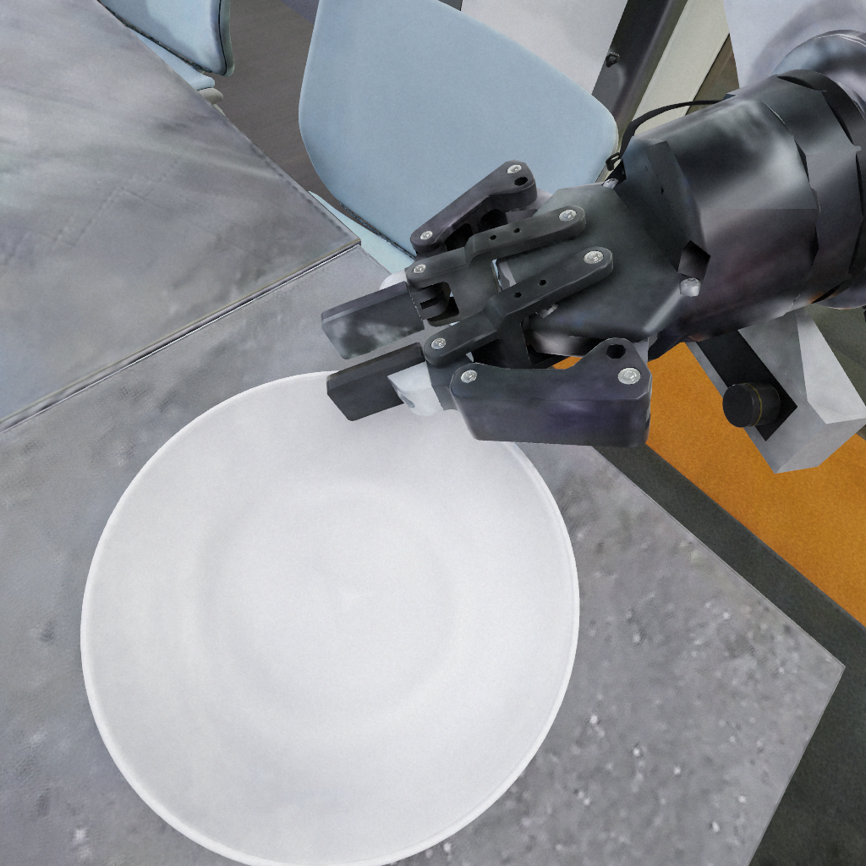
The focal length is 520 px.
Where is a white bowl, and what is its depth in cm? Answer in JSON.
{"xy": [275, 578], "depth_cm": 23.6}
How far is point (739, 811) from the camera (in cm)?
22.4
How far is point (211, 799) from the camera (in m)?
0.164
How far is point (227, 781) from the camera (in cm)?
17.7
